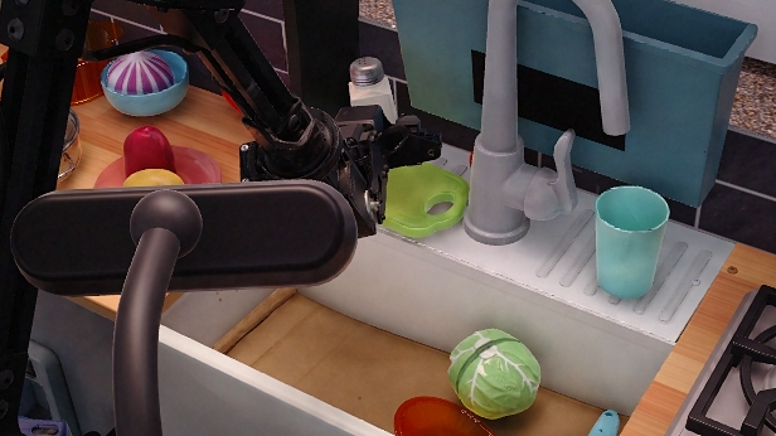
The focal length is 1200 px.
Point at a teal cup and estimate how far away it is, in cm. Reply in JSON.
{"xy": [629, 217], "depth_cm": 82.0}
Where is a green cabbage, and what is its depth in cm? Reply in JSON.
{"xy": [469, 345], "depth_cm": 82.7}
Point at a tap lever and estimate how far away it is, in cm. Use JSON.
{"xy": [543, 202], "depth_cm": 82.3}
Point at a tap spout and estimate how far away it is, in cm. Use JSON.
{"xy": [595, 6], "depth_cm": 72.3}
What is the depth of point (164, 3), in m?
0.457
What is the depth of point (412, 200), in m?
0.888
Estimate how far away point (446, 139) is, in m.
0.957
